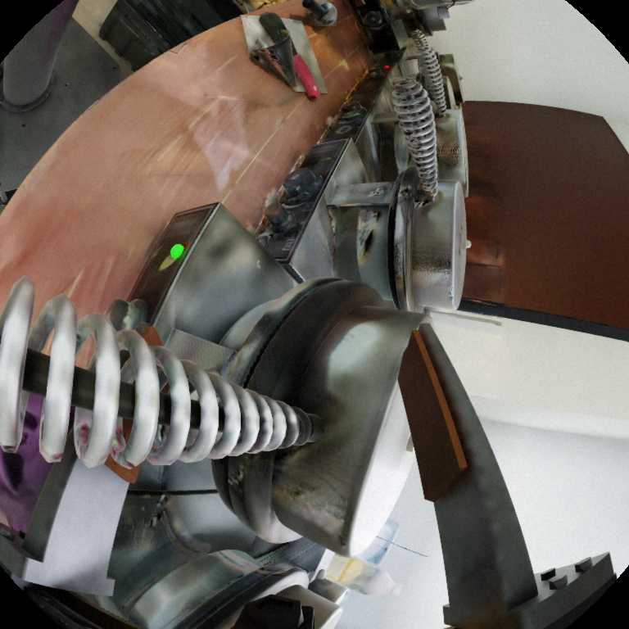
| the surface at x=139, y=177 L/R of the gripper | left |
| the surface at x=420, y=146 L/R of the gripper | right |
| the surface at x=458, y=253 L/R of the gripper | right |
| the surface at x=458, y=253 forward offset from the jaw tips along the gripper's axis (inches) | 8 |
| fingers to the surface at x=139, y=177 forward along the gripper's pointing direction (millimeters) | 196 |
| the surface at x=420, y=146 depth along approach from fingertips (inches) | 8 |
